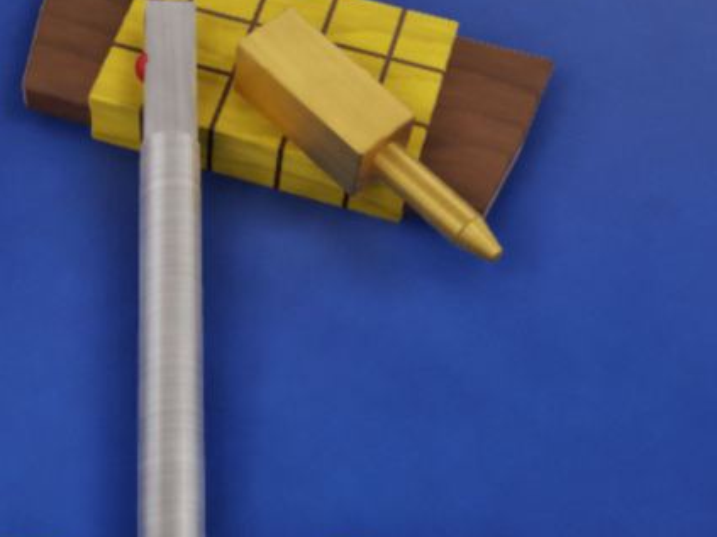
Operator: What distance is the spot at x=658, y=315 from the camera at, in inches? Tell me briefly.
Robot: Roughly 7.2 inches from the viewpoint.
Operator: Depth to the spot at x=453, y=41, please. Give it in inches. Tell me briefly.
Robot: Roughly 7.5 inches.
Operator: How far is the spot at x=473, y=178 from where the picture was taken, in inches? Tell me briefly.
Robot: Close to 7.1 inches.
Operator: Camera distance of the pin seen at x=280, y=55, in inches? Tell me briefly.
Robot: The pin seen at x=280, y=55 sits about 6.8 inches away.
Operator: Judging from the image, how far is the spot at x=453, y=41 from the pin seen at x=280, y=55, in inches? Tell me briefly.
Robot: roughly 1.2 inches
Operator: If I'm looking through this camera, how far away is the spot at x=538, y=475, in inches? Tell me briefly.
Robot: I'd estimate 6.6 inches.
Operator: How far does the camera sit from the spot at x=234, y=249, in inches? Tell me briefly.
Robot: It's 7.1 inches away.
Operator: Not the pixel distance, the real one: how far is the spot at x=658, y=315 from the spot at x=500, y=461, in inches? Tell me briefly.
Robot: Just about 1.3 inches.
